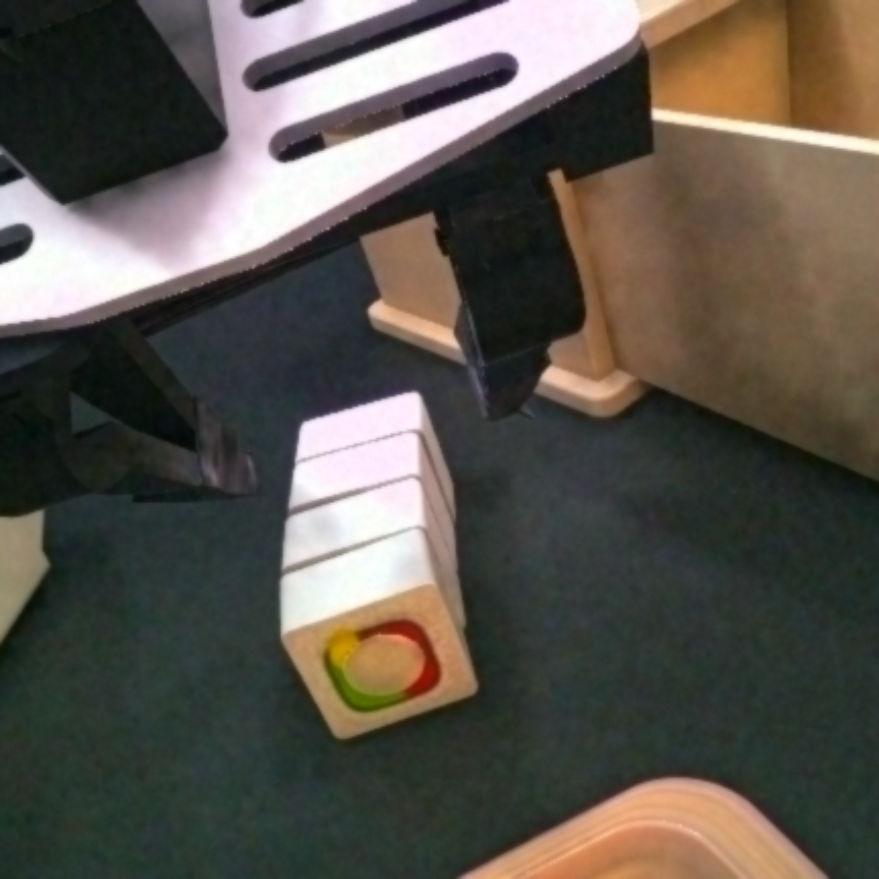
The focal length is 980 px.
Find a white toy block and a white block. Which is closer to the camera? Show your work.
White toy block: pixel (361, 658), depth ≈ 22.2 cm
White block: pixel (308, 532), depth ≈ 24.4 cm
Comparison: 22.2 < 24.4
Closer: white toy block
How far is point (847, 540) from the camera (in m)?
0.241
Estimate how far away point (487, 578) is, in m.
0.269
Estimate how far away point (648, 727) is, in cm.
21.3
